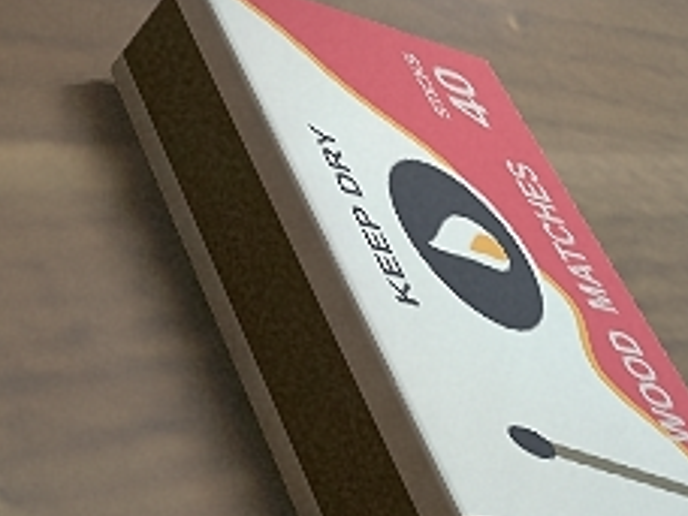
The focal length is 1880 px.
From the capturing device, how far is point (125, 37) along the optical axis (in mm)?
162

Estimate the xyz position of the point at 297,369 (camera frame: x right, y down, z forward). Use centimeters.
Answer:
(-0.3, 0.8, 13.2)

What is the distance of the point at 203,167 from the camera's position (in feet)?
0.469

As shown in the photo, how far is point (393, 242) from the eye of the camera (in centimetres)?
13.7

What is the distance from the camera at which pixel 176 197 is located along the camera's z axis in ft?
0.476

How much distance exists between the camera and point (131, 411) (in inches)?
5.00

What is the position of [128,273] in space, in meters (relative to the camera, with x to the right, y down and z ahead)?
(-0.016, 0.001, 0.138)

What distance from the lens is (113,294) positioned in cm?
13.5

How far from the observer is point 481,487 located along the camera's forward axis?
0.122 metres

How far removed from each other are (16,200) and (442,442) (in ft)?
0.118

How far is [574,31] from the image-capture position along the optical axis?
0.766ft

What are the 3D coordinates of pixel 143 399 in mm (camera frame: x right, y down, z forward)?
(-14, 10, 129)

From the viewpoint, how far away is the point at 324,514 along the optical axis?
12.8 cm
